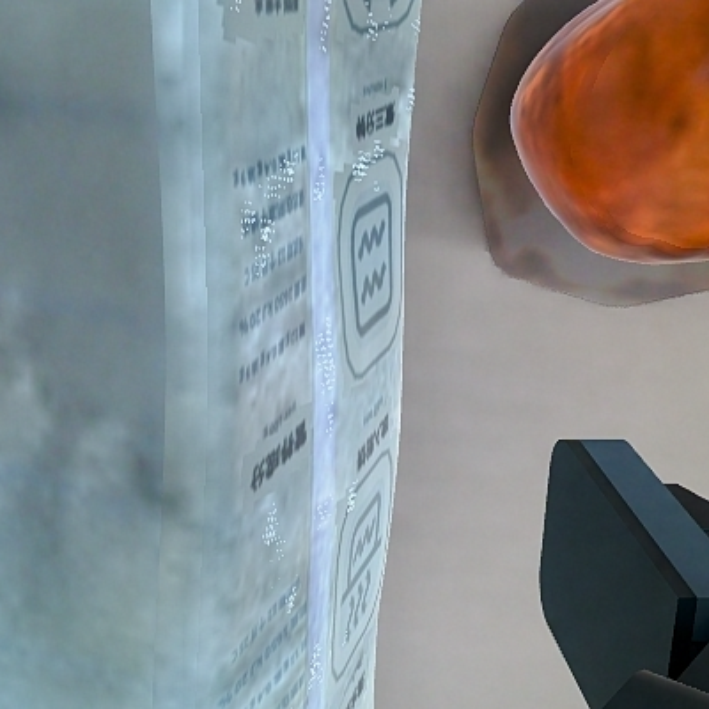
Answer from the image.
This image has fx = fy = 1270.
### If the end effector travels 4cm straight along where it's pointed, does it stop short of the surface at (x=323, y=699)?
yes

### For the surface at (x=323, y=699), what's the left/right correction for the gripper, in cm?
right by 2.7cm

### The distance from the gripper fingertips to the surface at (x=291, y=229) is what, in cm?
5.5cm

